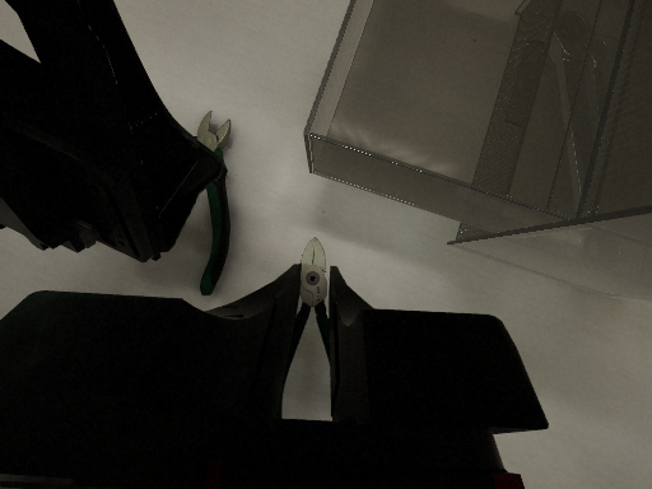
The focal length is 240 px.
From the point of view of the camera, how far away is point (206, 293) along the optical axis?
20.6 cm

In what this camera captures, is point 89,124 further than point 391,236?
No

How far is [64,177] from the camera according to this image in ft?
0.301

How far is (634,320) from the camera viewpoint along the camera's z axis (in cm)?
22.0

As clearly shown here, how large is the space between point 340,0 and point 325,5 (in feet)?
0.054

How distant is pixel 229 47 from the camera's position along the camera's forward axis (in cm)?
23.8

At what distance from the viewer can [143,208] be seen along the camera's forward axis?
0.096m

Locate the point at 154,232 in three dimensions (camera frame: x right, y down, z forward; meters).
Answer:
(-0.077, -0.005, 0.109)

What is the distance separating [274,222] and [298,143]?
0.080 meters

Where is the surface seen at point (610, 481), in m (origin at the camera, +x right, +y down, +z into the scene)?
(0.247, 0.206, 0.208)

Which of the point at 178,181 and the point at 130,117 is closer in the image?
the point at 130,117

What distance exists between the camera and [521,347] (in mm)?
217

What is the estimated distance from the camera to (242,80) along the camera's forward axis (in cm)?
23.6

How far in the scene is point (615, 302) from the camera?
0.724 ft

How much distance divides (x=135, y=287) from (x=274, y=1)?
1.016 ft

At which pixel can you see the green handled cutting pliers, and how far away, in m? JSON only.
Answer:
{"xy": [217, 203], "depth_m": 0.210}

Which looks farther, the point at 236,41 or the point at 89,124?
the point at 236,41

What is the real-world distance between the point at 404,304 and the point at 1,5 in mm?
493
